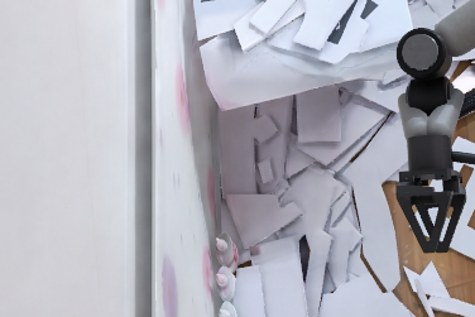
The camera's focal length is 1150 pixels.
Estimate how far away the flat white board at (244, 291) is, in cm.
178.9
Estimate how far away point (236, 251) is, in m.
1.77
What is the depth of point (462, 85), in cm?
183.5
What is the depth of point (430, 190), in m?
1.39
